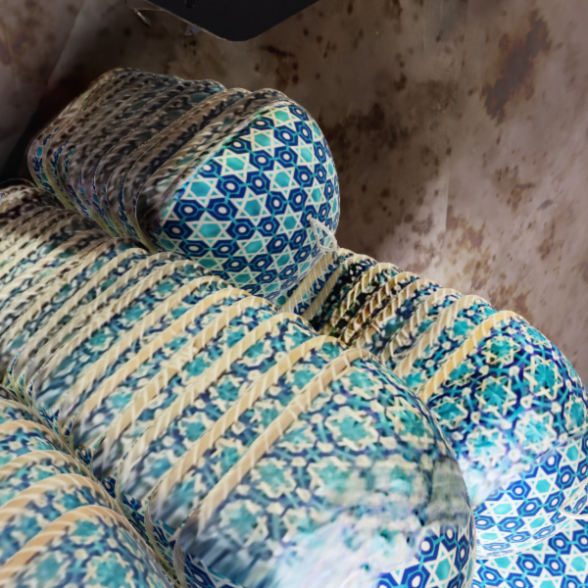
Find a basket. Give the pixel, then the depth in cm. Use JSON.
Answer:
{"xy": [349, 505], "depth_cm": 51.9}

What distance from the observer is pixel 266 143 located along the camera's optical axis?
797 mm

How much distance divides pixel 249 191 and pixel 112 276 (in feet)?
0.516

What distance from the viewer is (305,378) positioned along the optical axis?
0.587 m

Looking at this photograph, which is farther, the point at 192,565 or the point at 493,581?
the point at 493,581

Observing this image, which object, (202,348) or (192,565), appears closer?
(192,565)

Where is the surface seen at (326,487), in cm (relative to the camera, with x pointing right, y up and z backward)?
(2.1, -12.7, -52.4)

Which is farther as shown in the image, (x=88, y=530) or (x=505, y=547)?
(x=505, y=547)

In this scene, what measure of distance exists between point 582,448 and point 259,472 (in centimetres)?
36.5

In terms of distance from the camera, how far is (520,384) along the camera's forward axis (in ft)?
2.472

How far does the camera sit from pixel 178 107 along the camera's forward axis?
0.915m

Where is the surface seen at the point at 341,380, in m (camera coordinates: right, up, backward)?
(0.033, -0.062, -0.575)

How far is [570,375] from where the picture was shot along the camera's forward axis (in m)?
0.779

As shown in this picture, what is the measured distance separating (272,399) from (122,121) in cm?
50.3

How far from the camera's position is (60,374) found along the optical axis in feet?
2.236

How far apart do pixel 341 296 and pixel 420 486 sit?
0.422m

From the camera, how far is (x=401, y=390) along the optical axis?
574 millimetres

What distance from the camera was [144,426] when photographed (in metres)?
0.601
